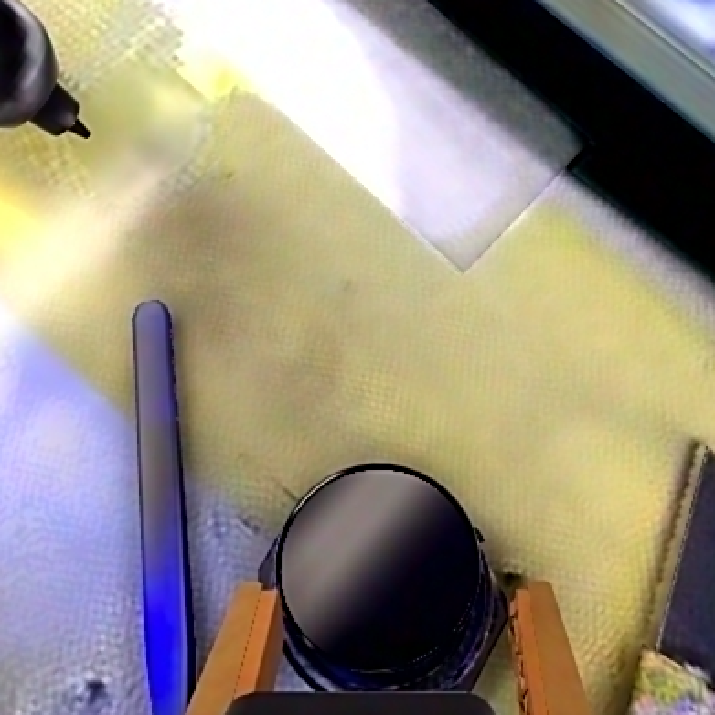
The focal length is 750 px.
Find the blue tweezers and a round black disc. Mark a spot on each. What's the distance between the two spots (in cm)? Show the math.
Blue tweezers: at (163, 469), depth ≈ 17.7 cm
Round black disc: at (355, 549), depth ≈ 16.2 cm
Difference across the image ≈ 4.9 cm
Depth difference = 17.7 − 16.2 = 1.5 cm
Total distance = √(difference across the image² + depth difference²) = √(4.9² + 1.5²) = 5.1 cm
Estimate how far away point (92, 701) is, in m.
0.172
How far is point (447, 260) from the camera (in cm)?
19.4
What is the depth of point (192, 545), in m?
0.179
